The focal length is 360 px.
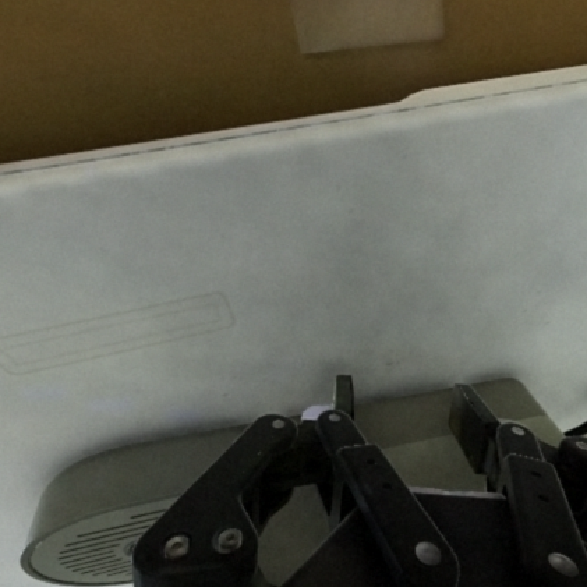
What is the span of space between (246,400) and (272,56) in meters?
0.14

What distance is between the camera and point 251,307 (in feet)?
0.44

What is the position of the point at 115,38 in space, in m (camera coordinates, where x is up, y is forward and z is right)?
(0.073, 0.120, -0.049)

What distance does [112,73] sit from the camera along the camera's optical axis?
0.410 feet

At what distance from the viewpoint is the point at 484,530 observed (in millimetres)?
71

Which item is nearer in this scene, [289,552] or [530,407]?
[289,552]

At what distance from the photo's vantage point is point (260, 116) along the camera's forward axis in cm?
13.6

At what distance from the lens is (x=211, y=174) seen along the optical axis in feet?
0.34

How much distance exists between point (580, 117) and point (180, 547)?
162mm

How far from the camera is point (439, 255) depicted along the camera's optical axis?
0.13 metres

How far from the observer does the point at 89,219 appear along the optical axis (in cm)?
10.8

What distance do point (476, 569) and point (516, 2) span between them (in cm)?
17.3

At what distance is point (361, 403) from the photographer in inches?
7.35

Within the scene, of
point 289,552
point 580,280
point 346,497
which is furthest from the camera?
point 580,280

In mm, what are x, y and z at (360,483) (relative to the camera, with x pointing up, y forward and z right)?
(-46, 78, 17)

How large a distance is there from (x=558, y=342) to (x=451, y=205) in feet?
0.43

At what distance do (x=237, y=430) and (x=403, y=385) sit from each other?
0.09 metres

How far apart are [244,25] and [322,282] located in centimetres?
8.3

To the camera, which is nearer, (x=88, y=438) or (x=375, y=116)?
(x=375, y=116)

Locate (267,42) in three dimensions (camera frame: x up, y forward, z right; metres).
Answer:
(0.078, 0.124, -0.005)

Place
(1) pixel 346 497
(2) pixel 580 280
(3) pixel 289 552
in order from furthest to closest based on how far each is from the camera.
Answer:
1. (2) pixel 580 280
2. (3) pixel 289 552
3. (1) pixel 346 497

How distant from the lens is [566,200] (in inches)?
4.99

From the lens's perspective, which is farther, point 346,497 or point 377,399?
point 377,399
